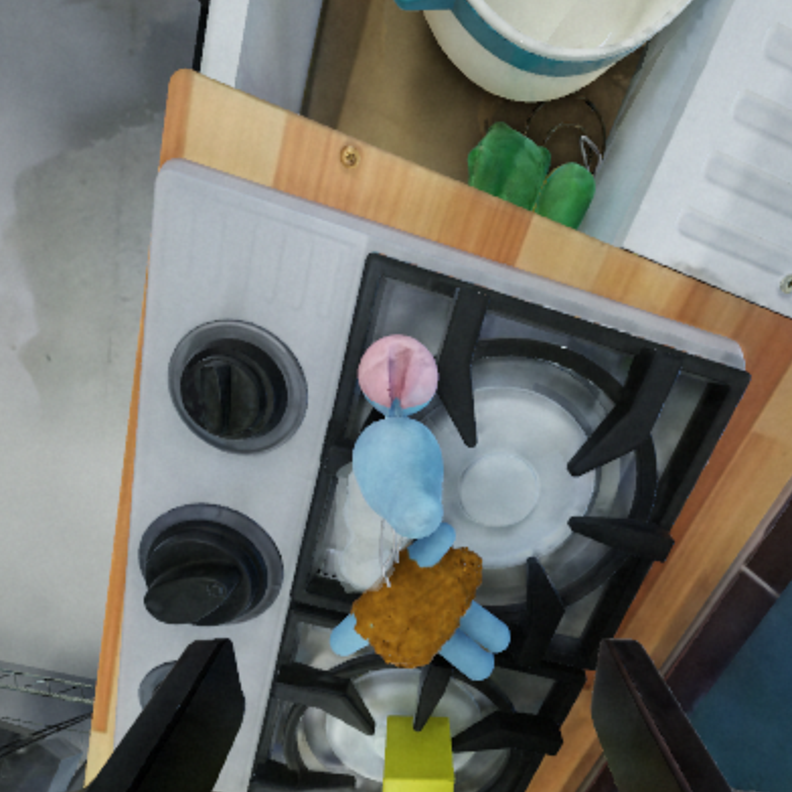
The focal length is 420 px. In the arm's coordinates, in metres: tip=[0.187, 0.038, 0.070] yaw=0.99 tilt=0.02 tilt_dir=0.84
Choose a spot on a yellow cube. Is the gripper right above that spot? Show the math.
Yellow cube: pixel (406, 776)
Going straight down, the gripper lands at: (420, 491)
Offset right in the picture ~ -0.006 m
Offset up in the picture ~ -0.113 m
Picture right, in the arm's axes = (cos(yaw), sin(yaw)) = (cos(0.99), sin(0.99)) = (0.549, 0.836)
Picture up, in the arm's axes = (-sin(yaw), cos(yaw)) = (-0.836, 0.549)
Move = offset right * picture right + offset up * picture up = -0.006 * (0.549, 0.836) + (-0.113) * (-0.836, 0.549) = (0.091, -0.067) m
New position = tip + move = (0.187, 0.038) + (0.091, -0.067) = (0.278, -0.029) m
Distance to move = sqrt(0.091**2 + (-0.067)**2) = 0.113 m
Lined up (within 0.02 m)? 0.113 >= 0.02, so no
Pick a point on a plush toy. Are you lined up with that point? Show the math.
Plush toy: pixel (408, 616)
Going straight down, the gripper lands at: (420, 491)
Offset right in the picture ~ -0.004 m
Offset up in the picture ~ -0.025 m
Picture right, in the arm's axes = (cos(yaw), sin(yaw)) = (cos(0.99), sin(0.99)) = (0.549, 0.836)
Picture up, in the arm's axes = (-sin(yaw), cos(yaw)) = (-0.836, 0.549)
Move = offset right * picture right + offset up * picture up = -0.004 * (0.549, 0.836) + (-0.025) * (-0.836, 0.549) = (0.019, -0.017) m
New position = tip + move = (0.187, 0.038) + (0.019, -0.017) = (0.206, 0.021) m
Distance to move = sqrt(0.019**2 + (-0.017)**2) = 0.025 m
Lined up (within 0.02 m)? 0.025 >= 0.02, so no
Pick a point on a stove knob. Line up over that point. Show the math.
Stove knob: pixel (203, 572)
Going straight down, the gripper lands at: (420, 491)
Offset right in the picture ~ -0.081 m
Offset up in the picture ~ -0.027 m
Picture right, in the arm's axes = (cos(yaw), sin(yaw)) = (cos(0.99), sin(0.99)) = (0.549, 0.836)
Picture up, in the arm's axes = (-sin(yaw), cos(yaw)) = (-0.836, 0.549)
Move = offset right * picture right + offset up * picture up = -0.081 * (0.549, 0.836) + (-0.027) * (-0.836, 0.549) = (-0.022, -0.083) m
New position = tip + move = (0.187, 0.038) + (-0.022, -0.083) = (0.165, -0.045) m
Distance to move = sqrt((-0.022)**2 + (-0.083)**2) = 0.086 m
Lined up before the move (within 0.02 m)? 0.086 >= 0.02, so no
